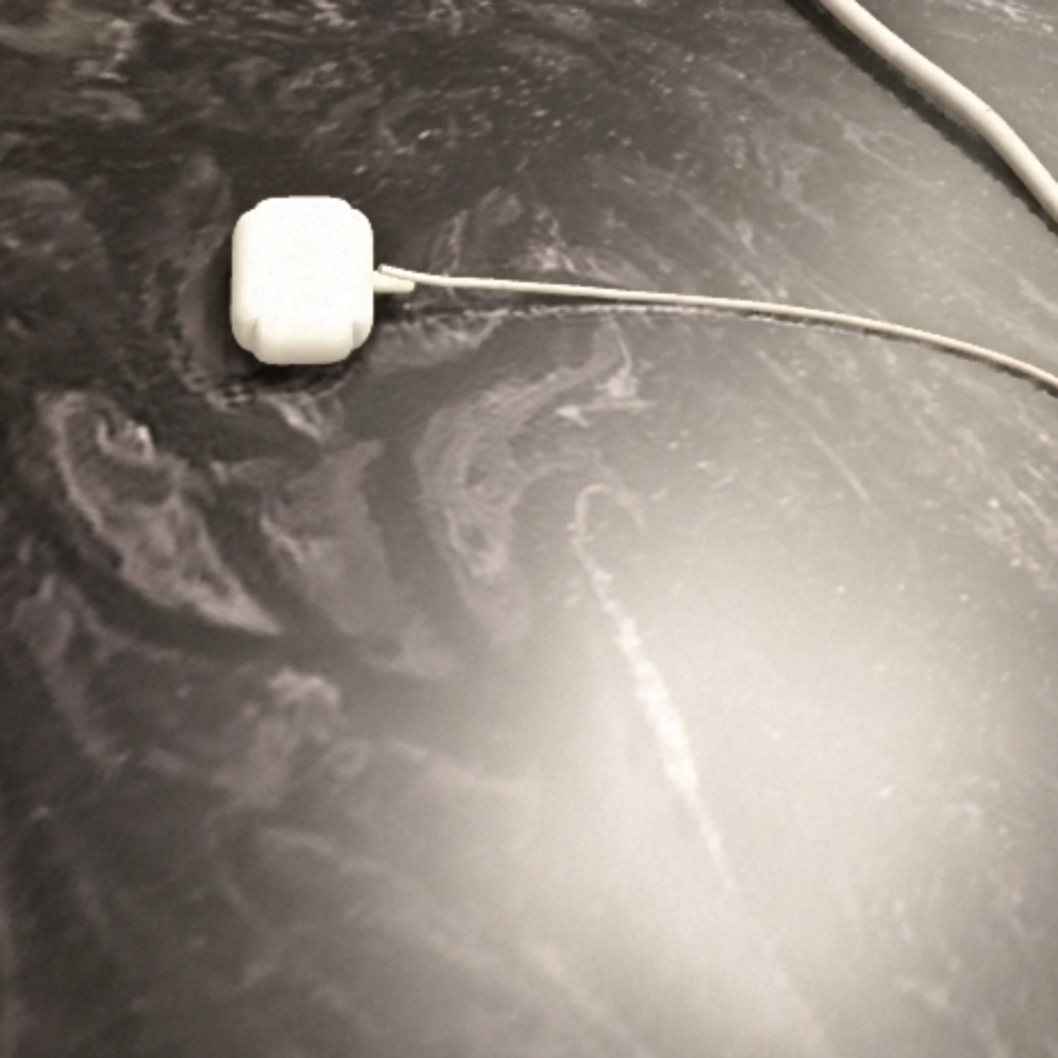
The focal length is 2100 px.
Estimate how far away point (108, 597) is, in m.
0.590
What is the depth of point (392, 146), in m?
0.705
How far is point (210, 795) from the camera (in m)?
0.556
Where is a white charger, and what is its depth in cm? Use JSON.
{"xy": [312, 255], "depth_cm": 64.5}
